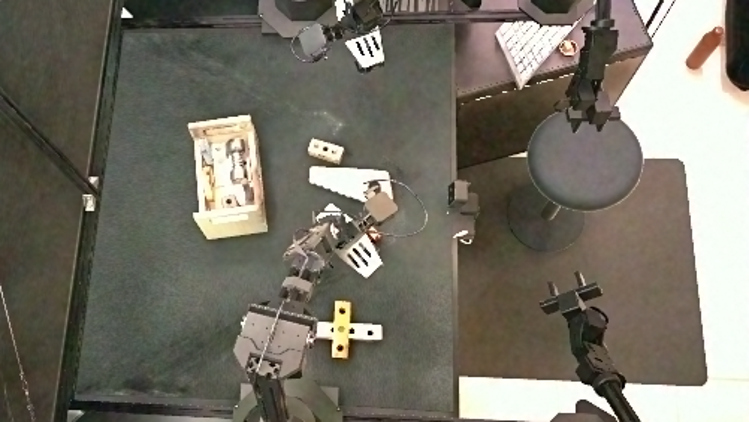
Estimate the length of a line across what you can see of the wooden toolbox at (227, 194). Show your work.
True size ≈ 23.4 cm
Opposite edges: (220, 120), (232, 236)
Apparent size = √((232 − 220)² + (236 − 120)²) = 117 px
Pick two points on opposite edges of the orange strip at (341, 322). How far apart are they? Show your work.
True size ≈ 10.9 cm
Opposite edges: (339, 357), (343, 300)
Apparent size = √((343 − 339)² + (357 − 300)²) = 57 px
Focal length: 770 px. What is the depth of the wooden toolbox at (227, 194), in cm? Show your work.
Depth = focal length × true size / apparent size = 770 × 23.4 / 117 = 154.0 cm
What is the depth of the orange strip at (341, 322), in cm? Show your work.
Depth = focal length × true size / apparent size = 770 × 10.9 / 57 = 147.2 cm
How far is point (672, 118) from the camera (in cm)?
233.3
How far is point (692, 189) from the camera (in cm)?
226.0
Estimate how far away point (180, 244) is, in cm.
158.3
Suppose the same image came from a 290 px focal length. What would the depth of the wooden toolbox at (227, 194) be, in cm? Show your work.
Depth = focal length × true size / apparent size = 290 × 23.4 / 117 = 58.0 cm
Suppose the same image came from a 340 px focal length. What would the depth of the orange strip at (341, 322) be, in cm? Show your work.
Depth = focal length × true size / apparent size = 340 × 10.9 / 57 = 65.0 cm
